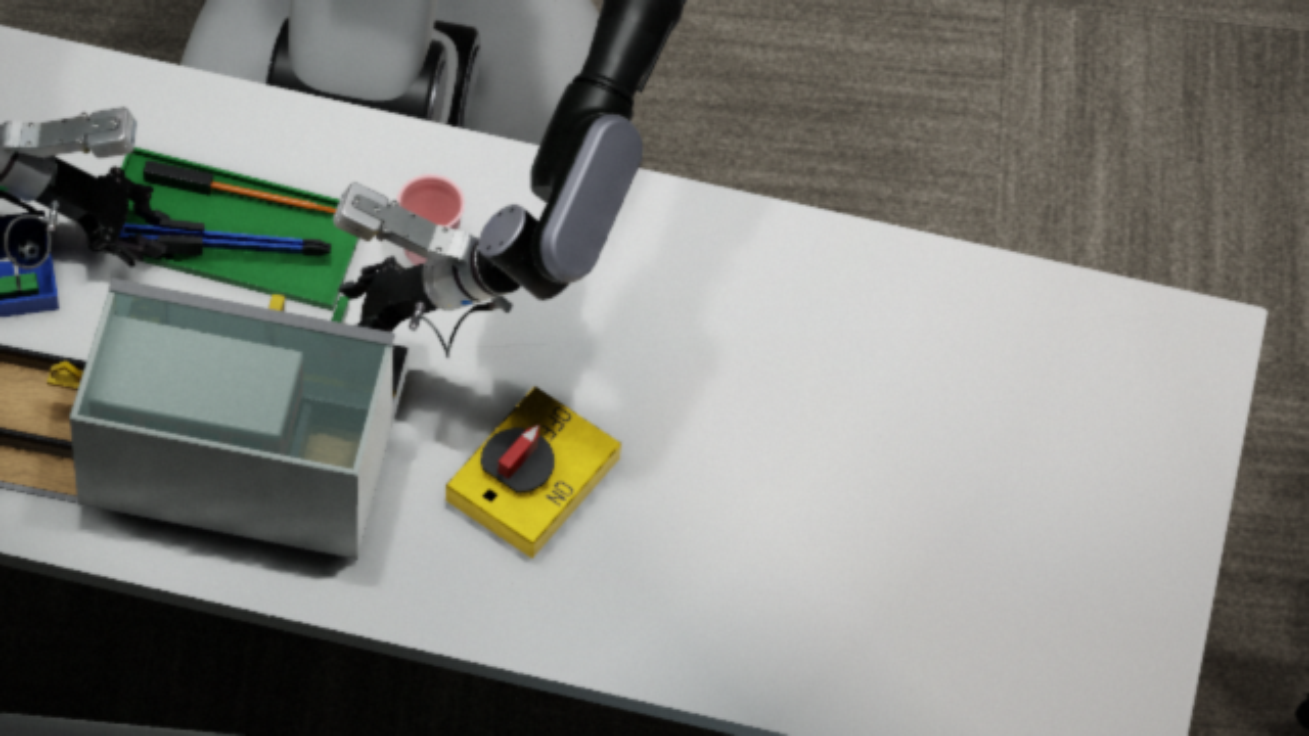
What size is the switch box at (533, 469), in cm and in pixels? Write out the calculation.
Real size ≈ 14.8 cm
Opposite edges: (484, 526), (580, 417)
Size in the image = sqrt((580 - 484)^2 + (526 - 417)^2) = 145 px
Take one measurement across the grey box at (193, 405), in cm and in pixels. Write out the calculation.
Real size ≈ 22.4 cm
Opposite edges: (171, 521), (215, 298)
Size in the image = sqrt((215 - 171)^2 + (521 - 298)^2) = 227 px
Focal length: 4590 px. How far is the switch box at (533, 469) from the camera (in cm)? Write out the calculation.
Depth = focal length * real size / size in the image = 4590 * 14.8 / 145 = 468.5 cm
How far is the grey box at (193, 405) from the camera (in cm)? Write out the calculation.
Depth = focal length * real size / size in the image = 4590 * 22.4 / 227 = 452.9 cm
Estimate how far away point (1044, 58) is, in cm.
573.9
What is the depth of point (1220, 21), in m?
5.785
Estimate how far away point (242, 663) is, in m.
5.222
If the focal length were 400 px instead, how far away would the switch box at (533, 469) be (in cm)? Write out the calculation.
Depth = focal length * real size / size in the image = 400 * 14.8 / 145 = 40.8 cm
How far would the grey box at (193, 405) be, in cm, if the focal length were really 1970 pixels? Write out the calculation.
Depth = focal length * real size / size in the image = 1970 * 22.4 / 227 = 194.4 cm
